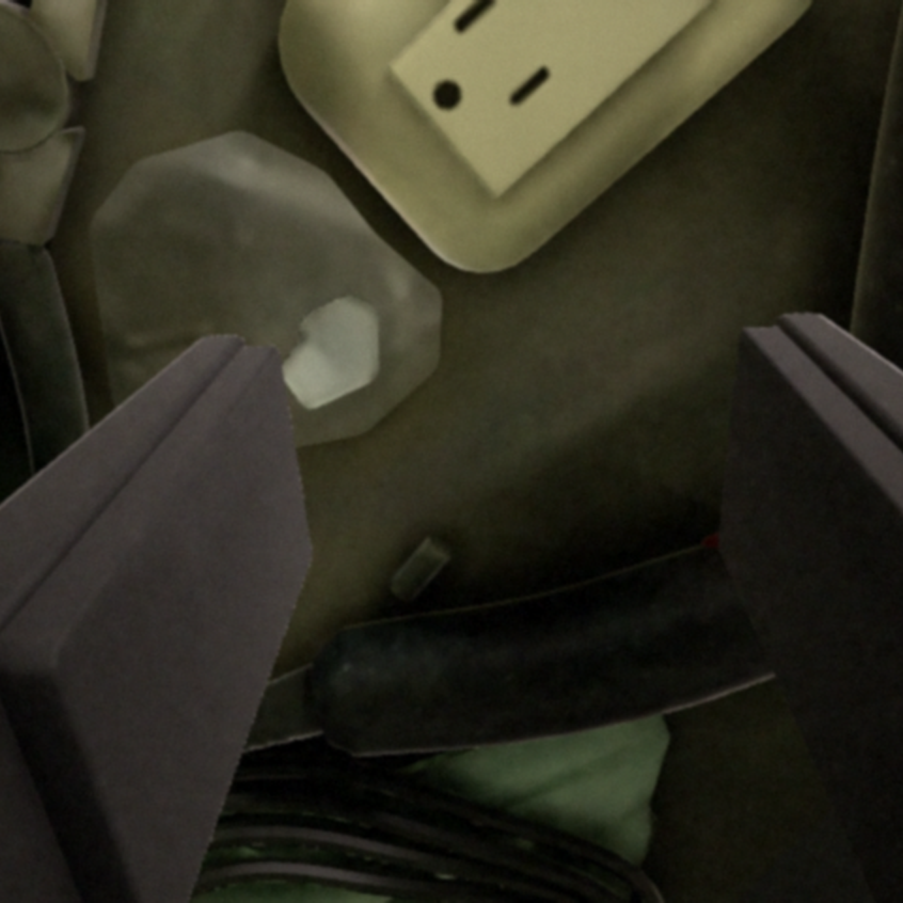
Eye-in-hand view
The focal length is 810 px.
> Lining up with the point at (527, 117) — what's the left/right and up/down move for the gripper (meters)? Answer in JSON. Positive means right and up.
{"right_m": 0.004, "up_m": 0.022}
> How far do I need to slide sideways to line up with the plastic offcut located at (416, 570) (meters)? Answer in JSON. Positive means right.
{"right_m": -0.021}
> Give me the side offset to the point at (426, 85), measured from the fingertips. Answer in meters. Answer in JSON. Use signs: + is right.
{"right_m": -0.013}
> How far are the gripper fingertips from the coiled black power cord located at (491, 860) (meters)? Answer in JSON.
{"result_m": 0.213}
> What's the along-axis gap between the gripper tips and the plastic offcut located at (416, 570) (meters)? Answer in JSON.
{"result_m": 0.106}
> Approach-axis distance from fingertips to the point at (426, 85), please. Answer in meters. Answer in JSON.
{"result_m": 0.080}
